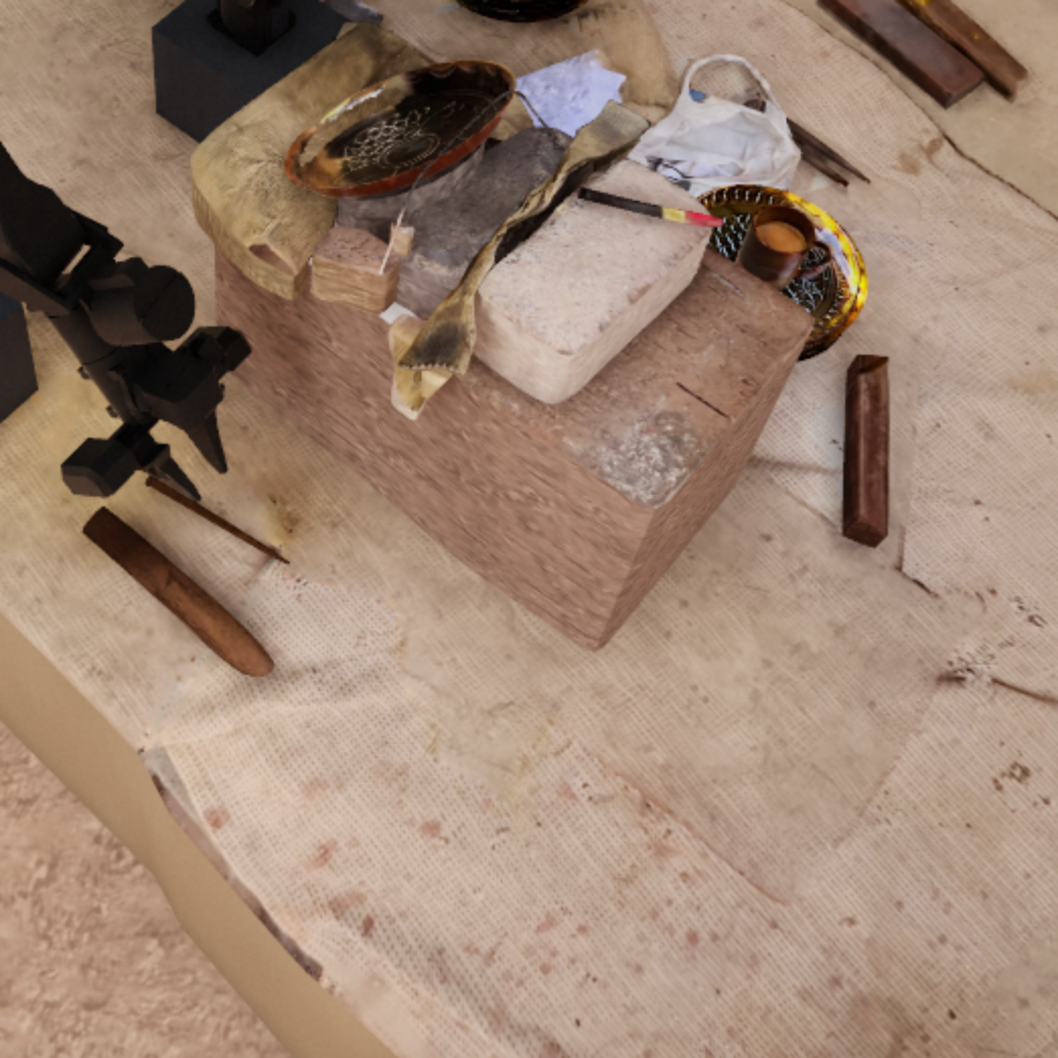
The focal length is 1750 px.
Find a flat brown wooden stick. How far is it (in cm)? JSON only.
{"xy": [217, 619], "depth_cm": 156.3}
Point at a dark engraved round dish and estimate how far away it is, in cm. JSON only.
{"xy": [424, 102], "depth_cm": 149.9}
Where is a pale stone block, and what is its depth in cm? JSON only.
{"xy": [625, 280], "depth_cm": 136.5}
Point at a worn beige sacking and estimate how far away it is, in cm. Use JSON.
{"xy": [236, 213], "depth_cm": 144.7}
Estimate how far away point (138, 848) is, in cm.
184.0
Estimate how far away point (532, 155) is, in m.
1.45
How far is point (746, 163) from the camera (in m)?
1.84
